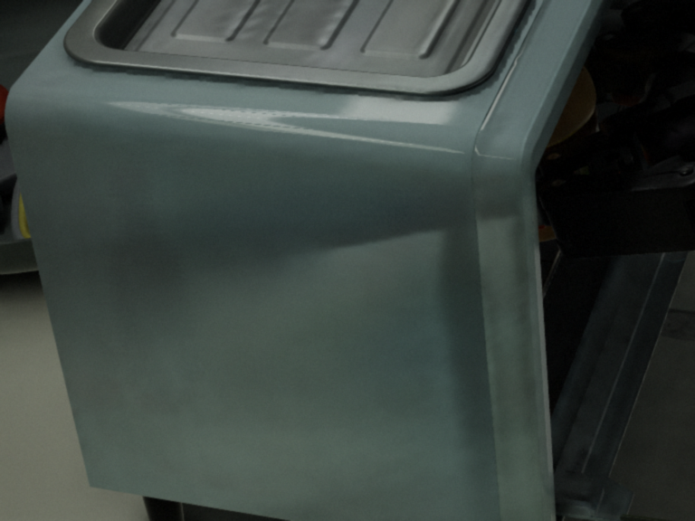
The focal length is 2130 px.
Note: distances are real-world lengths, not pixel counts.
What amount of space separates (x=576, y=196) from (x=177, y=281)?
138 mm

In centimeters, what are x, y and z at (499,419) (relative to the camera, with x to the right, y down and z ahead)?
(5.1, 5.3, 71.6)

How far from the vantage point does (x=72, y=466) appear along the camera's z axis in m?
0.865

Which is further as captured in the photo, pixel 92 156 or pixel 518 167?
pixel 92 156

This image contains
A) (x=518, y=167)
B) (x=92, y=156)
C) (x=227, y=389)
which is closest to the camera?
(x=518, y=167)

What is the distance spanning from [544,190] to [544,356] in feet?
0.198

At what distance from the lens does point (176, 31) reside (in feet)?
2.435

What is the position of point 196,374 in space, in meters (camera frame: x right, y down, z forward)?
(-0.053, 0.040, 0.749)

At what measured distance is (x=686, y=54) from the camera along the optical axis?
763 millimetres

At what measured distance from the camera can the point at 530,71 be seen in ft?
2.245

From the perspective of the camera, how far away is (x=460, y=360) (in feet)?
2.315

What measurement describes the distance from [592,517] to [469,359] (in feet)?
0.285

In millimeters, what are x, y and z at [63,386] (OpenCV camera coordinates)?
(-121, 54, 907)

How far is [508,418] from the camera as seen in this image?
71.4cm

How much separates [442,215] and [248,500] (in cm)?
16.4

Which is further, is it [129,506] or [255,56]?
[129,506]

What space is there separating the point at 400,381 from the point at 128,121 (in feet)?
0.416

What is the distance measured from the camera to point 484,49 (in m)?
0.691

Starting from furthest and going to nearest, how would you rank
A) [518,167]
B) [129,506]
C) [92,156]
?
[129,506], [92,156], [518,167]

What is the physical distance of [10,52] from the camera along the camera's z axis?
1.131 m

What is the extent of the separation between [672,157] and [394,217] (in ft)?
0.339

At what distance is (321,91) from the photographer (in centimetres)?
68.7
